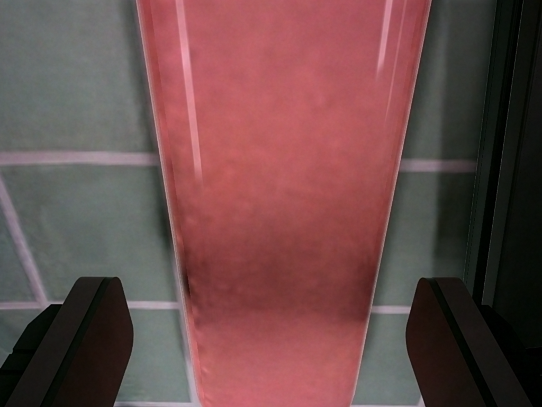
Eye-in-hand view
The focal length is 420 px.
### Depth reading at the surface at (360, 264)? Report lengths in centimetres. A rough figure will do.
8

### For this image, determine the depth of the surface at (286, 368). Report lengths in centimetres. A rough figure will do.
10

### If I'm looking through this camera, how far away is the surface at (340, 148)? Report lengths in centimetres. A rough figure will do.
7

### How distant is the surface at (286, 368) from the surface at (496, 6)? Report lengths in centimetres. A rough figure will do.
9

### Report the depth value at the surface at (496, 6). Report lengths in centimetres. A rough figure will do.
8

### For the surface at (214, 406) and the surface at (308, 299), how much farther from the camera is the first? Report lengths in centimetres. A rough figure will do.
2

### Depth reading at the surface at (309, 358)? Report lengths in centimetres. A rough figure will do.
10

